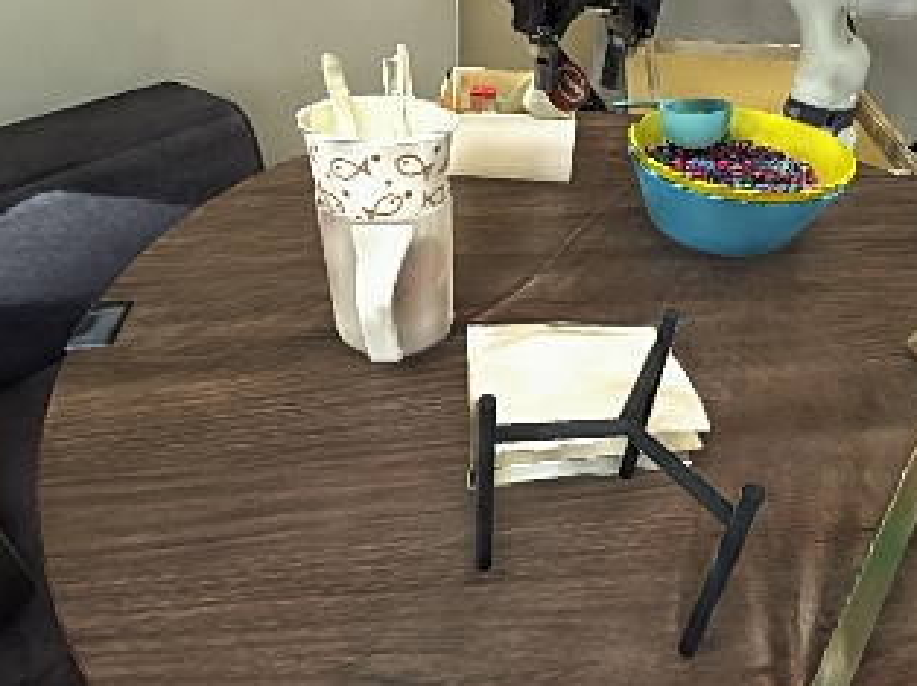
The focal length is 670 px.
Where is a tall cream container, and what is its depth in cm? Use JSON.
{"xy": [375, 261], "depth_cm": 36.0}
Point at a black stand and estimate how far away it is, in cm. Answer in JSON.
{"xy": [690, 480], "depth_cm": 24.1}
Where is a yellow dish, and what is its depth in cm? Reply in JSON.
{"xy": [775, 126], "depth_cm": 59.6}
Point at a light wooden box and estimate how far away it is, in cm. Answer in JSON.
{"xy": [553, 141], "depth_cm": 61.7}
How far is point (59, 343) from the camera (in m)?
1.373
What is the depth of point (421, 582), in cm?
31.1
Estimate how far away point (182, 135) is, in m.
1.454
